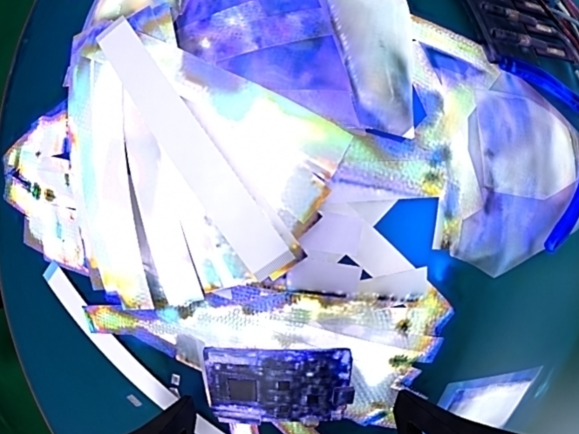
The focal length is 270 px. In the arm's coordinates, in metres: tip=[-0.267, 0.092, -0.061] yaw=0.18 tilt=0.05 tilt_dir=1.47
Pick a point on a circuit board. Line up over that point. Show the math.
Circuit board: pixel (263, 376)
Where the gripper would land: (296, 398)
Error right in the picture ≈ -0.014 m
Error up in the picture ≈ 0.012 m
Picture right, in the arm's axes = (cos(yaw), sin(yaw)) = (cos(0.18), sin(0.18)) = (0.984, 0.179)
Picture up, in the arm's axes = (-sin(yaw), cos(yaw)) = (-0.179, 0.984)
Move = error right × picture right + error up × picture up = -0.014 × (0.984, 0.179) + 0.012 × (-0.179, 0.984) = (-0.016, 0.009) m
New position = tip + move = (-0.267, 0.092) + (-0.016, 0.009) = (-0.283, 0.101) m
Distance to move = √((-0.016)² + 0.009²) = 0.018 m
Already lined up (within 0.02 m)? 0.018 < 0.02, so yes
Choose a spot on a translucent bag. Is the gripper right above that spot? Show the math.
Translucent bag: pixel (510, 163)
Where the gripper would land: (296, 398)
Error right in the picture ≈ 0.099 m
Error up in the picture ≈ 0.102 m
Picture right, in the arm's axes = (cos(yaw), sin(yaw)) = (cos(0.18), sin(0.18)) = (0.984, 0.179)
Picture up, in the arm's axes = (-sin(yaw), cos(yaw)) = (-0.179, 0.984)
Move = error right × picture right + error up × picture up = 0.099 × (0.984, 0.179) + 0.102 × (-0.179, 0.984) = (0.079, 0.118) m
New position = tip + move = (-0.267, 0.092) + (0.079, 0.118) = (-0.188, 0.210) m
Distance to move = √(0.079² + 0.118²) = 0.142 m
Lined up (within 0.02 m)? 0.142 ≥ 0.02, so no
